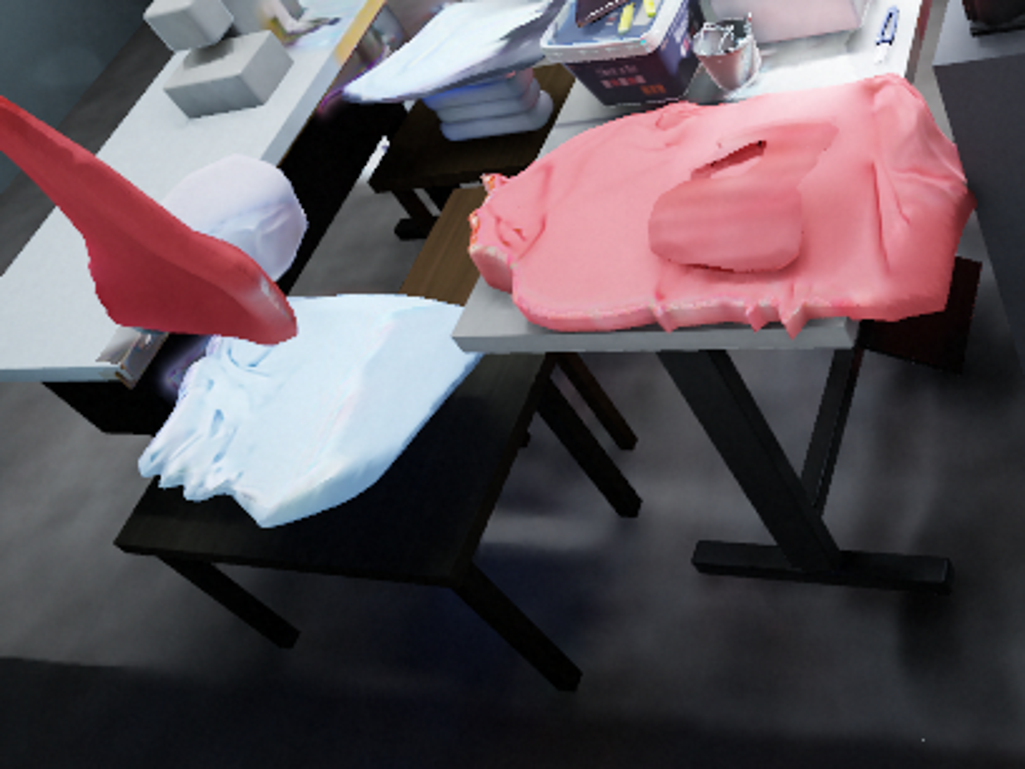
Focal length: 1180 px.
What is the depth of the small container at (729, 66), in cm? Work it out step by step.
True span ≈ 7.9 cm
Edge pixels: (705, 69), (753, 36)
Span in pixels = √((753 − 705)² + (69 − 36)²) = 58 px
Depth = focal length × true span / span in pixels = 1180 × 7.9 / 58 = 160.7 cm
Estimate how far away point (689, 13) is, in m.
1.678
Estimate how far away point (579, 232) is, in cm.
150.3
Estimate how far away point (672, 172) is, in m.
1.514
